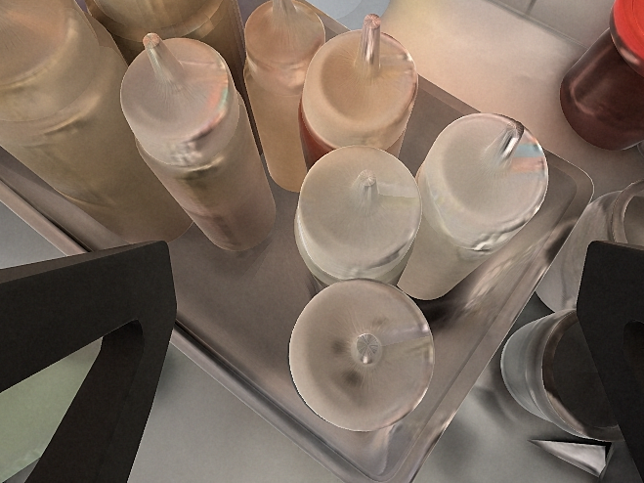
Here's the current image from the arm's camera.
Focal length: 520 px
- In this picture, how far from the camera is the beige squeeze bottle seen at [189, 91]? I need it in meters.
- Roughly 0.198m.
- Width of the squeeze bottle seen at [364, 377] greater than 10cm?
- No
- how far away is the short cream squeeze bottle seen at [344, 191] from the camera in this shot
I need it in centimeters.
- Close to 18.6cm.
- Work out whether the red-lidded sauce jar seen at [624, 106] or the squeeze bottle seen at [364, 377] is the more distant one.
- The red-lidded sauce jar lies farther out.
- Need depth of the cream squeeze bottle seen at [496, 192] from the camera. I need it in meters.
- Around 0.189m.
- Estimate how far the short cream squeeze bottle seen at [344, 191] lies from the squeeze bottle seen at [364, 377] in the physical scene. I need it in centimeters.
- About 6.3cm, straight-line.
